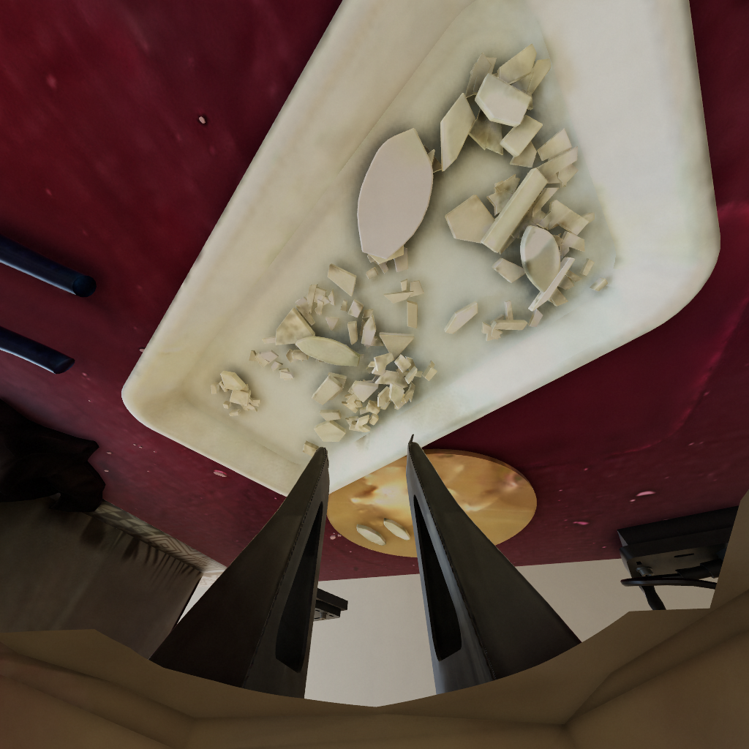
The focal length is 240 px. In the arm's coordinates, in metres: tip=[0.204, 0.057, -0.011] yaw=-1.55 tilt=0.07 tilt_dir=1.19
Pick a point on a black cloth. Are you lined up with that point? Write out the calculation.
Black cloth: at (55, 467)
Where the gripper would land: (373, 379)
Gap right in the picture: about -0.275 m
Gap up in the picture: about -0.098 m
Picture right, in the arm's axes = (cos(yaw), sin(yaw)) = (cos(-1.55), sin(-1.55)) = (0.021, -1.000)
Picture up, in the arm's axes = (-sin(yaw), cos(yaw)) = (1.000, 0.021)
Move = gap right * picture right + gap up * picture up = -0.275 * (0.021, -1.000) + (-0.098) * (1.000, 0.021) = (-0.104, 0.273) m
Goal = tip + move = (0.204, 0.057) + (-0.104, 0.273) = (0.100, 0.330) m
Length of the move = sqrt((-0.104)^2 + 0.273^2) = 0.292 m
Lined up (within 0.02 m)? 0.292 >= 0.02, so no
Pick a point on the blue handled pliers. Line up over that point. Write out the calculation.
Blue handled pliers: at (69, 277)
Where the gripper would land: (373, 379)
Gap right in the picture: about -0.143 m
Gap up in the picture: about 0.060 m
Picture right, in the arm's axes = (cos(yaw), sin(yaw)) = (cos(-1.55), sin(-1.55)) = (0.021, -1.000)
Picture up, in the arm's axes = (-sin(yaw), cos(yaw)) = (1.000, 0.021)
Move = gap right * picture right + gap up * picture up = -0.143 * (0.021, -1.000) + 0.060 * (1.000, 0.021) = (0.057, 0.144) m
Goal = tip + move = (0.204, 0.057) + (0.057, 0.144) = (0.261, 0.201) m
Length of the move = sqrt(0.057^2 + 0.144^2) = 0.155 m
Lined up to begin with (within 0.02 m)? 0.155 >= 0.02, so no
